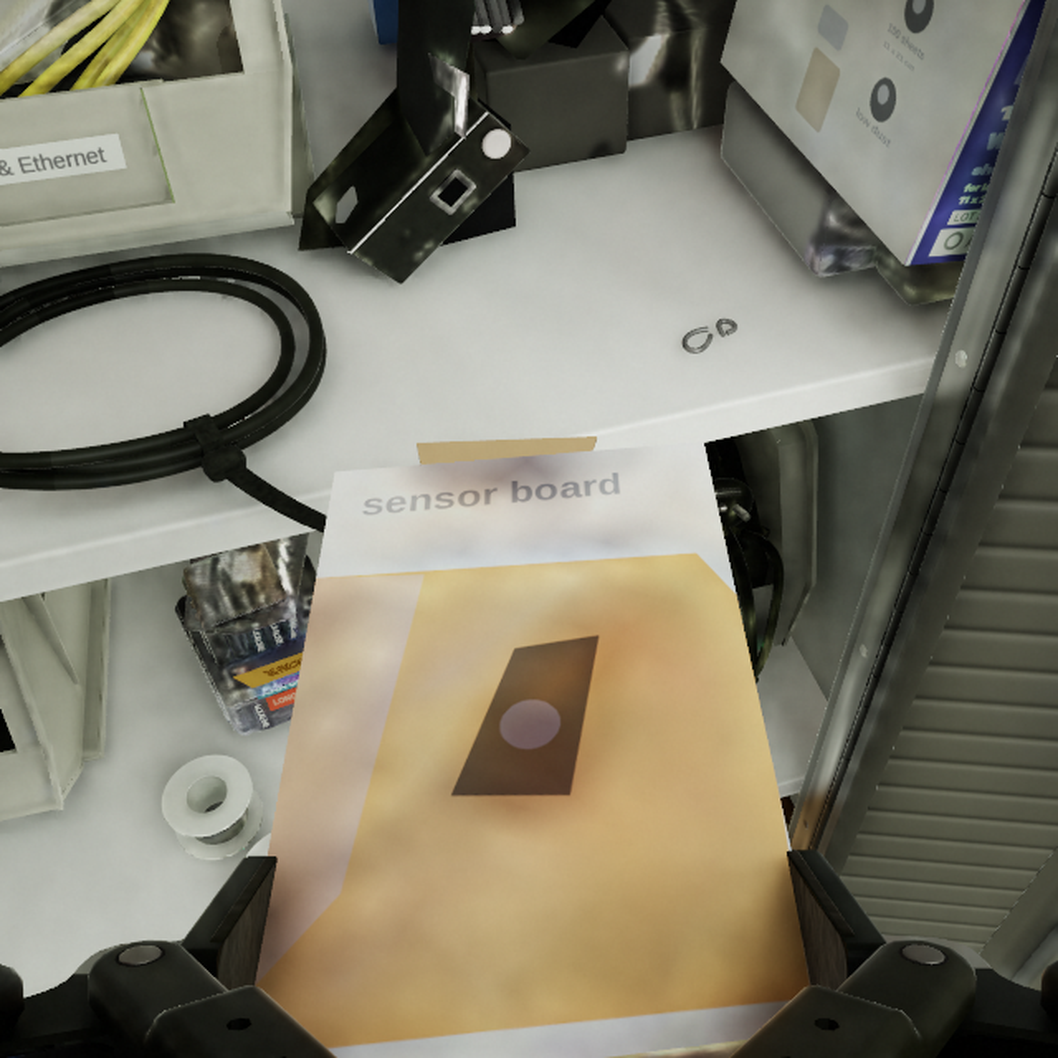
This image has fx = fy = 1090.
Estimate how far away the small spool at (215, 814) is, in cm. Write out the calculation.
Physical size ≈ 5.8 cm
Edges: (189, 762), (235, 852)
Size in pixels = √((235 − 189)² + (852 − 762)²) = 101 px
Distance = focal length × physical size ÷ size in pixels = 1090 × 5.8 ÷ 101 = 62.6 cm
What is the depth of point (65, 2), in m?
0.433
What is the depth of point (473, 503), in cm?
23.1
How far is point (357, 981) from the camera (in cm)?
15.9
